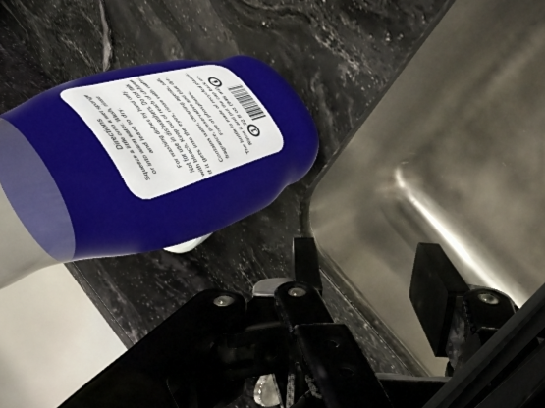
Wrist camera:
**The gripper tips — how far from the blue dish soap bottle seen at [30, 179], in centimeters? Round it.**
14 cm

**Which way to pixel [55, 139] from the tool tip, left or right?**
Left

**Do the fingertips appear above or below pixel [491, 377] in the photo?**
Above

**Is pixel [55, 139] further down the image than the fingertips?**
No

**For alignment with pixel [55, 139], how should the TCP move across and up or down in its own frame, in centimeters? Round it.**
Left by 13 cm, up by 3 cm

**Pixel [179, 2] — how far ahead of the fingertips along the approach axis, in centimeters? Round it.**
26 cm

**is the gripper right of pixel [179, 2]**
Yes

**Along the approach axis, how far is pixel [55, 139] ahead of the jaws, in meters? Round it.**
0.06 m

